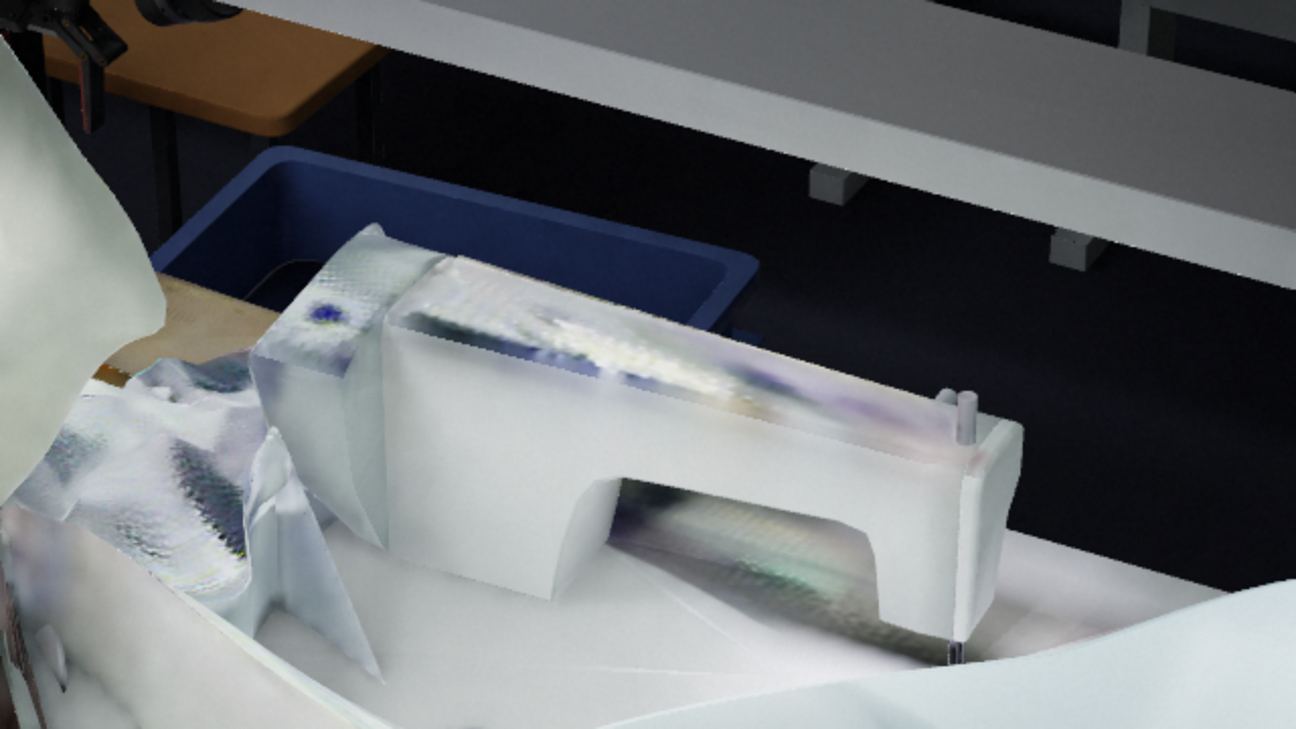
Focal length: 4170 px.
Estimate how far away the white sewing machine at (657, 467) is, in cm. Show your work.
Real size ≈ 61.9 cm
Edge pixels: (250, 352), (1000, 564)
Apparent size = sqrt((1000 - 250)^2 + (564 - 352)^2) = 779 px
Depth = focal length * real size / apparent size = 4170 * 61.9 / 779 = 331.4 cm
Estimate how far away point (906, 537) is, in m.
3.20
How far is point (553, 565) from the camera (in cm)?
337.2
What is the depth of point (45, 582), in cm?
328.2
